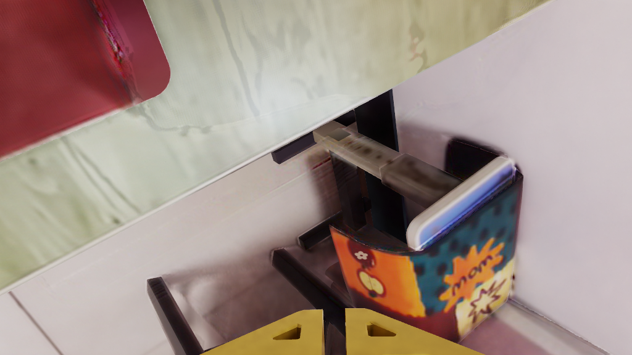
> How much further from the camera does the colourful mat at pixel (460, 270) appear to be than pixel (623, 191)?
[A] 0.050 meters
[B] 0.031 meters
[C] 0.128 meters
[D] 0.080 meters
[C]
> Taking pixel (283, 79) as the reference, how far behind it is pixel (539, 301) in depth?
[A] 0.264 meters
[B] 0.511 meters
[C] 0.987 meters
[B]
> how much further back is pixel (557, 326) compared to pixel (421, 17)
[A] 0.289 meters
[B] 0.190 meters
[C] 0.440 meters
[C]
